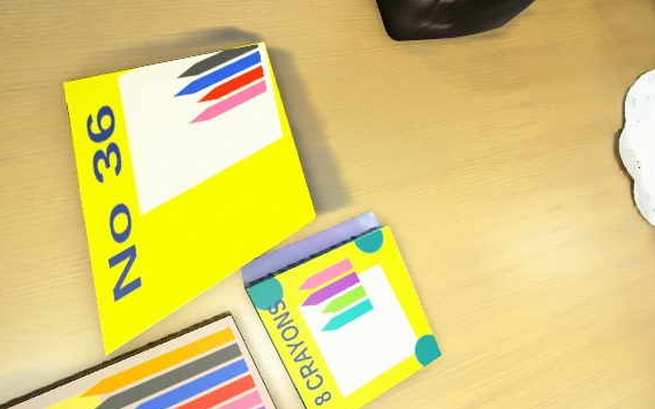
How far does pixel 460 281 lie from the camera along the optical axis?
0.473m

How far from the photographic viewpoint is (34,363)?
349mm

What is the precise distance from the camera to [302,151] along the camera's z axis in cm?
44.1

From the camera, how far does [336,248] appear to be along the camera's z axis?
419 mm

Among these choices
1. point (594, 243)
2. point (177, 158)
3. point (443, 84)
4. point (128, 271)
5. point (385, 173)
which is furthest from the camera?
point (594, 243)

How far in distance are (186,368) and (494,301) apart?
338 mm

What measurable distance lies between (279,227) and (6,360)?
245 mm

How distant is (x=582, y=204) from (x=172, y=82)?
1.681 ft

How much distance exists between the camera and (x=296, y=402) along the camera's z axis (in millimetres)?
404

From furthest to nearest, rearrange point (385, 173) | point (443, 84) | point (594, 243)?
point (594, 243) > point (443, 84) > point (385, 173)

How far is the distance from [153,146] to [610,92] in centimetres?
60.1

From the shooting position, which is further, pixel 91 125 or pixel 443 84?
pixel 443 84

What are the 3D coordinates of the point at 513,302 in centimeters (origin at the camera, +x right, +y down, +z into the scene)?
(22.0, 11.5, 48.9)

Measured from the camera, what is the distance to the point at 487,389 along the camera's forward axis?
46.3 cm

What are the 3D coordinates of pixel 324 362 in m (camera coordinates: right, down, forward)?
(-0.003, 0.151, 0.399)

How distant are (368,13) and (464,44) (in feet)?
0.427

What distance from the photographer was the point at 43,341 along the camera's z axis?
1.159ft

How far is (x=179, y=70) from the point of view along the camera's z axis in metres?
0.390

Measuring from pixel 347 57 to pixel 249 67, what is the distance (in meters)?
0.121

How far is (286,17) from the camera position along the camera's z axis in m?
0.457

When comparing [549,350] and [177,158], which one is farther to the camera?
[549,350]

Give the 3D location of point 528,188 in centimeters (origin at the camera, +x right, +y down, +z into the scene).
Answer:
(25.2, -2.0, 51.8)

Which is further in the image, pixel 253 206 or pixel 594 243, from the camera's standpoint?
pixel 594 243
